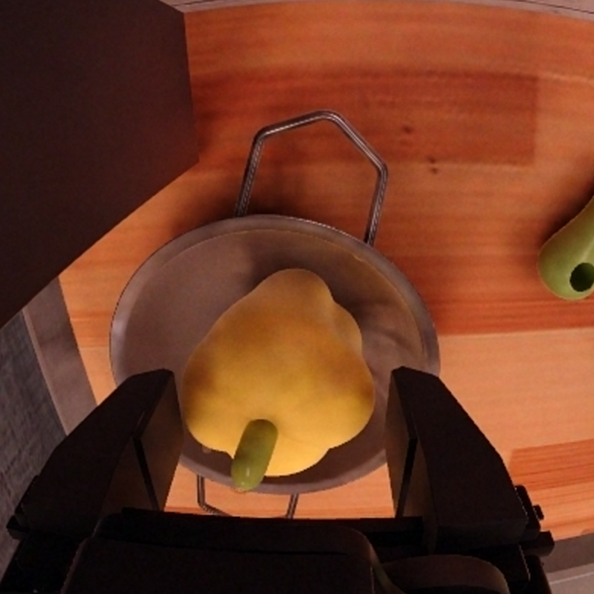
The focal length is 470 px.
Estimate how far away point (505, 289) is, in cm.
15.7
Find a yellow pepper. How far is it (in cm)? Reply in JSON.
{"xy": [262, 375], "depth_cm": 10.4}
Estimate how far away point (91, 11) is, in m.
0.063
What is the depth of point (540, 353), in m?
0.169
